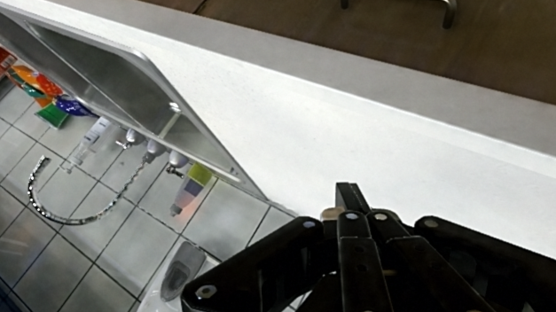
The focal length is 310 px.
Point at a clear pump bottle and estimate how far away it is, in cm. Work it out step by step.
Position in the image: (87, 147)
Edges: (65, 172), (112, 119)
Span in pixels = √((112 - 65)² + (172 - 119)²) = 71 px
Actual span ≈ 22.5 cm
Depth = focal length × actual span / span in pixels = 310 × 22.5 / 71 = 98.2 cm
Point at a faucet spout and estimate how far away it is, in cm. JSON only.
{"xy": [126, 187], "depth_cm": 92.2}
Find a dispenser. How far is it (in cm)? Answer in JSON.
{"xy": [181, 270], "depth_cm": 74.3}
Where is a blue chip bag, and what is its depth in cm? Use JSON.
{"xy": [61, 101], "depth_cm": 111.5}
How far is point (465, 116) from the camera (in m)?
0.201
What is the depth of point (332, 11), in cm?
31.5
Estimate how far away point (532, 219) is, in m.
0.246
